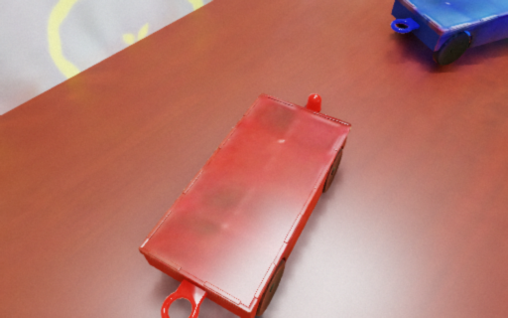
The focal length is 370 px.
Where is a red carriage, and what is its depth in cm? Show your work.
Location: (299, 155)
Opposite edges: (197, 172), (293, 248)
Size in pixels = √((293 - 197)² + (248 - 172)²) = 122 px
True size ≈ 7.8 cm
Depth = focal length · true size / size in pixels = 370 · 7.8 / 122 = 23.7 cm
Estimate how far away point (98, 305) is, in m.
0.236
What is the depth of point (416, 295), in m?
0.234
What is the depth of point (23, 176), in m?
0.303
